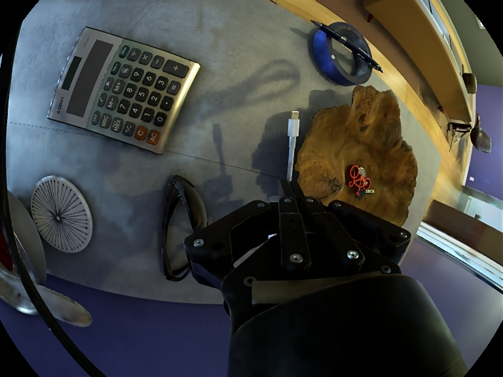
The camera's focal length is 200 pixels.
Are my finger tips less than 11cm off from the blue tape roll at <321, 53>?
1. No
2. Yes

1.

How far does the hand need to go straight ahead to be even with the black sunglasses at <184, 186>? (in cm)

1.7cm

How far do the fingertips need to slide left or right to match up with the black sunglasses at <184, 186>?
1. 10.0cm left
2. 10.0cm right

1.

